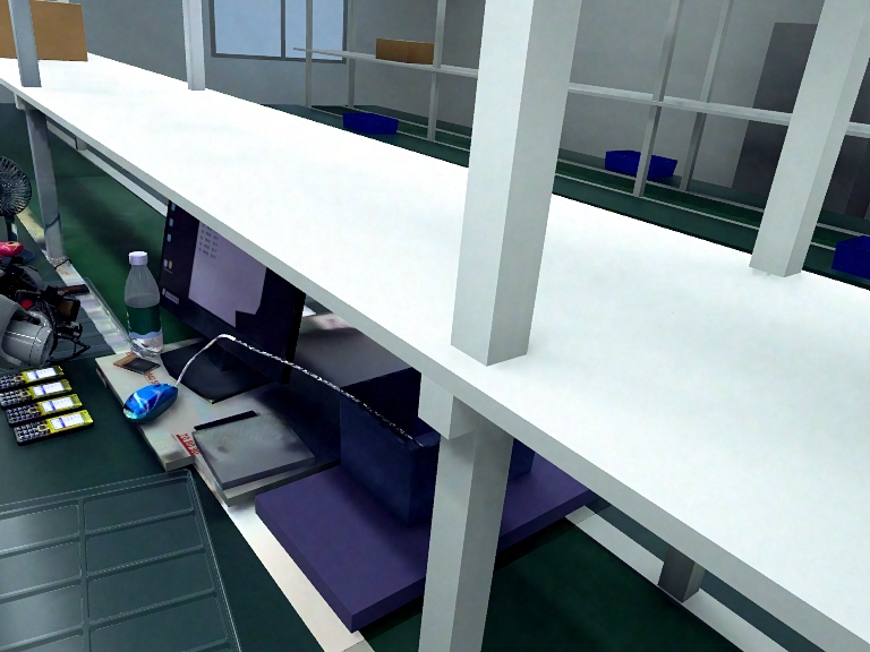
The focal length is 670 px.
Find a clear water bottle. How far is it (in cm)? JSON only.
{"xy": [138, 303], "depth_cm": 142.2}
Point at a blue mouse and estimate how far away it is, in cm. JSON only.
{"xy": [155, 402], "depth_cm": 126.0}
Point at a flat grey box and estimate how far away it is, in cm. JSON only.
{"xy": [246, 443], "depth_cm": 119.4}
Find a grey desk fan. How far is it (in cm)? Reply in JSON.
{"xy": [8, 188], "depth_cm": 200.9}
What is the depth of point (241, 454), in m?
1.16
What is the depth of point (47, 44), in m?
2.70
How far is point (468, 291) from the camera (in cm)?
51.2
